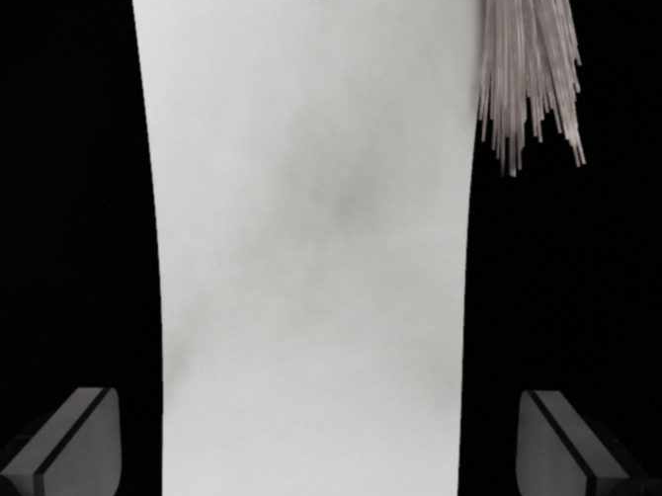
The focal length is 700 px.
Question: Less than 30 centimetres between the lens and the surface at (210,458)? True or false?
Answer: true

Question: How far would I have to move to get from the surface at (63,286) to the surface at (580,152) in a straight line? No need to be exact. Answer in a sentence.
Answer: The 3D distance between the surface at (63,286) and the surface at (580,152) comes to 11 centimetres.

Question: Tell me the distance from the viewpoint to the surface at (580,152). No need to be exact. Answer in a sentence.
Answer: Along the camera's viewing axis, the surface at (580,152) is 15 centimetres out.

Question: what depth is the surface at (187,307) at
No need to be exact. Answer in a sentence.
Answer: In camera coordinates, the surface at (187,307) has a depth of 15 centimetres.

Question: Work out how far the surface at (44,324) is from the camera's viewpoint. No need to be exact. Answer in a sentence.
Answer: The estimated depth of the surface at (44,324) from the camera is 15 centimetres.

